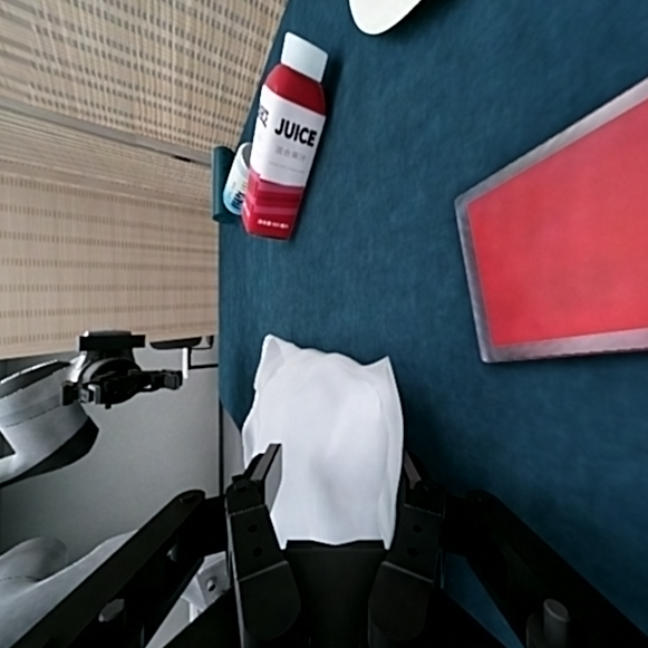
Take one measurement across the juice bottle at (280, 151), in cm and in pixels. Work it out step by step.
Physical span ~ 6.9 cm
Opposite edges: (253, 147), (313, 157)
Apparent span = sqrt((313 - 253)**2 + (157 - 147)**2) = 61 px
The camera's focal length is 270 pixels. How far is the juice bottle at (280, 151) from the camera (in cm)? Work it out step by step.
Depth = focal length * physical span / apparent span = 270 * 6.9 / 61 = 30.5 cm
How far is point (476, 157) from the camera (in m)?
0.14
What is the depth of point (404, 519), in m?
0.09
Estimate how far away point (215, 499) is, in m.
0.11
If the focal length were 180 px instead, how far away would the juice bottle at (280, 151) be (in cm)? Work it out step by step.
Depth = focal length * physical span / apparent span = 180 * 6.9 / 61 = 20.4 cm
